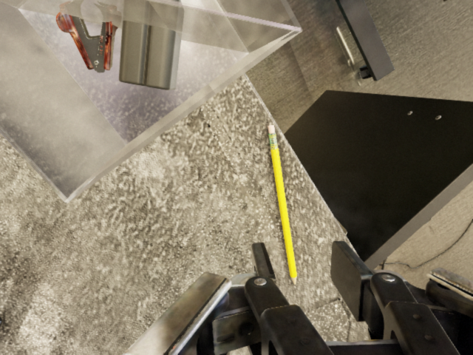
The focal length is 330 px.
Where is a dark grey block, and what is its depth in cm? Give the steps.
Pixel: (148, 48)
Endpoints: (145, 86), (152, 26)
Apparent span = sqrt((152 - 145)^2 + (86 - 26)^2) = 60 px
Physical span ≈ 4.3 cm
Depth = focal length * physical span / apparent span = 330 * 4.3 / 60 = 23.6 cm
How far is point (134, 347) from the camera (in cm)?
8.4
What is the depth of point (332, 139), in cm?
77.3
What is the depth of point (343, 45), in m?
1.134
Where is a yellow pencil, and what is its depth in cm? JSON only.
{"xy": [276, 150], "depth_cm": 32.8}
